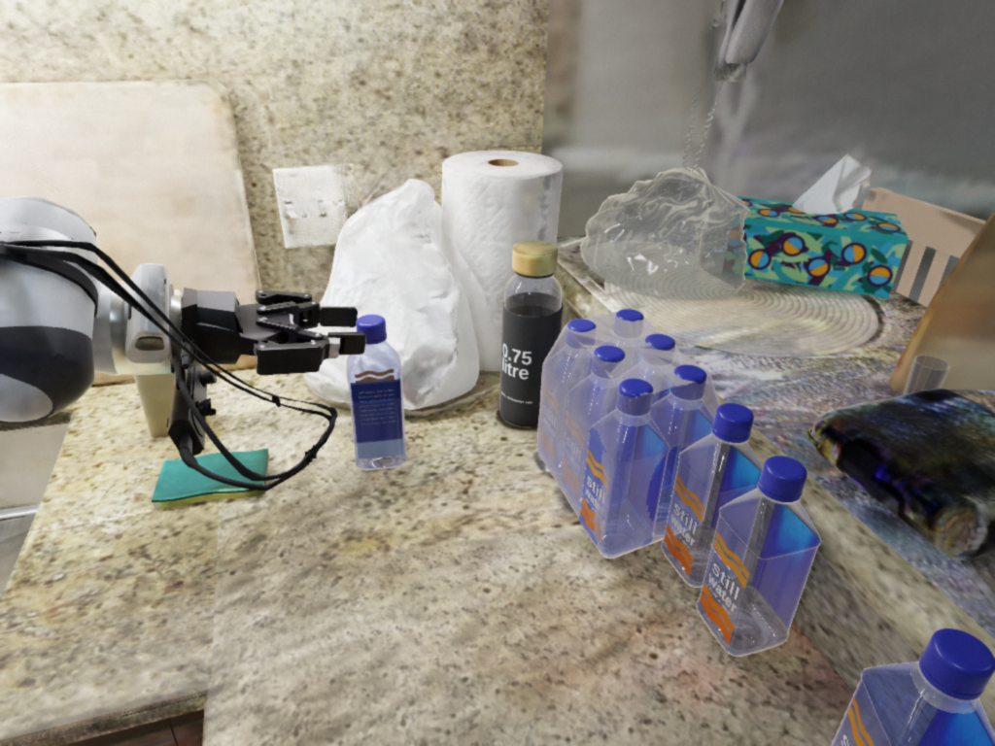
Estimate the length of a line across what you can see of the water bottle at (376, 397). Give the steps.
Actual size ~ 18.1 cm
Opposite edges: (368, 314), (384, 469)
Apparent size = sqrt((384 - 368)**2 + (469 - 314)**2) = 156 px
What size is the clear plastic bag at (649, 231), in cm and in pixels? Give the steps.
Actual size ~ 22.9 cm
Opposite edges: (586, 227), (742, 237)
Apparent size = sqrt((742 - 586)**2 + (237 - 227)**2) = 156 px
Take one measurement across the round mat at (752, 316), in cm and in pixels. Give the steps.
Actual size ~ 33.2 cm
Opposite edges: (607, 296), (874, 334)
Apparent size = sqrt((874 - 607)**2 + (334 - 296)**2) = 270 px
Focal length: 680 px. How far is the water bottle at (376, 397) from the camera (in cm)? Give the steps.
Depth = focal length * actual size / apparent size = 680 * 18.1 / 156 = 78.9 cm
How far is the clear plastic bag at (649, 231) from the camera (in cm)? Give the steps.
Depth = focal length * actual size / apparent size = 680 * 22.9 / 156 = 99.8 cm
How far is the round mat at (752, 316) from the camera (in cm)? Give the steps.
Depth = focal length * actual size / apparent size = 680 * 33.2 / 270 = 83.6 cm
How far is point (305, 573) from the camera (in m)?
0.648
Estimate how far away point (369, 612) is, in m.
0.610
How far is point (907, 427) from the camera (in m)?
0.578
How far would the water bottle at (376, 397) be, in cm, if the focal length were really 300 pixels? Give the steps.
Depth = focal length * actual size / apparent size = 300 * 18.1 / 156 = 34.8 cm
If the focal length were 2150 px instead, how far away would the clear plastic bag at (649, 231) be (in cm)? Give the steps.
Depth = focal length * actual size / apparent size = 2150 * 22.9 / 156 = 315.6 cm
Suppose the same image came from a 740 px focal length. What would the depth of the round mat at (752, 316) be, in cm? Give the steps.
Depth = focal length * actual size / apparent size = 740 * 33.2 / 270 = 91.0 cm
